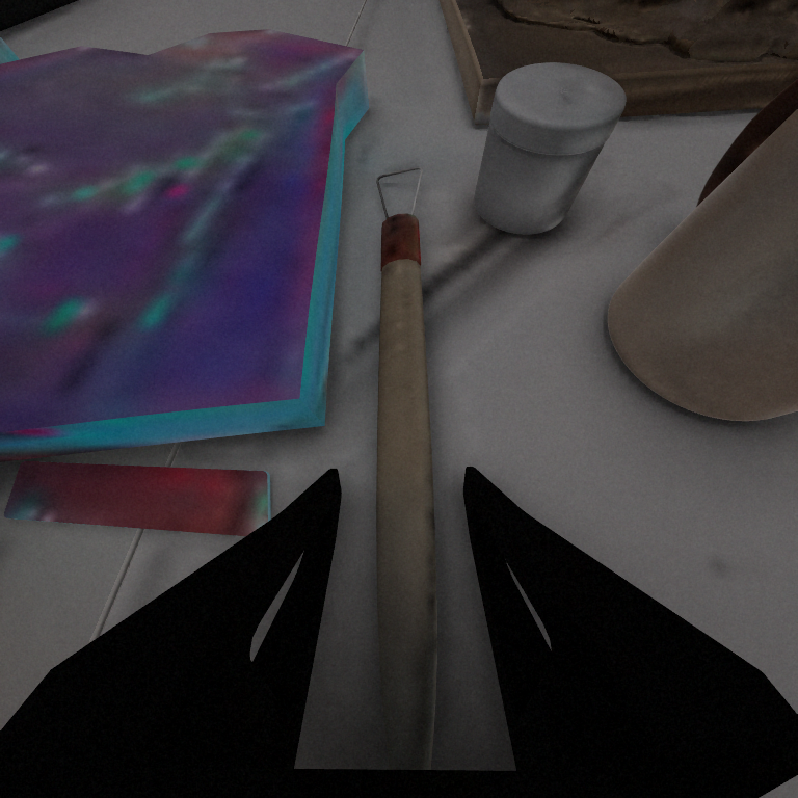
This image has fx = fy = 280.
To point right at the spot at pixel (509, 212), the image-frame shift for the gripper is up.
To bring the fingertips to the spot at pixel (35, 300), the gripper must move 0.158 m to the left, 0.059 m up and 0.044 m forward.
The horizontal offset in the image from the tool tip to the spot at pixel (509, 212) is 0.062 m to the right.
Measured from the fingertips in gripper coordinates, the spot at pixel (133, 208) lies 0.138 m to the left, 0.097 m up and 0.090 m forward.
